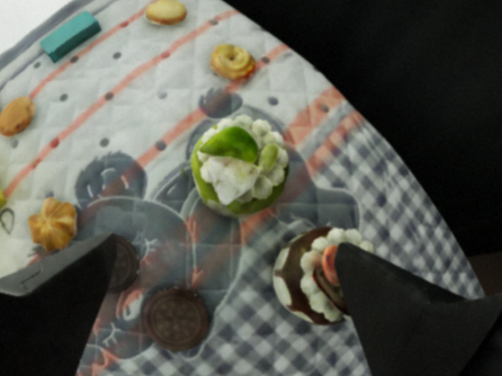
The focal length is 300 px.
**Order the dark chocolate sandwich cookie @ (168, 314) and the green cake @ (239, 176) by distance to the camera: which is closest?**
The green cake.

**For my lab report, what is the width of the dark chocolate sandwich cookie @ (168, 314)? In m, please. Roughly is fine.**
About 0.05m.

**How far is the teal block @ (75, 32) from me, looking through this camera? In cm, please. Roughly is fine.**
About 23cm.

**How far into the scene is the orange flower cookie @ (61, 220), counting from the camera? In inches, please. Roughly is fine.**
About 8in.

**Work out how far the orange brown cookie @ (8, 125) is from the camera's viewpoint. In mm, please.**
About 223mm.

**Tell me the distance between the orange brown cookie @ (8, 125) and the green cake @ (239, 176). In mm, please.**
About 225mm.

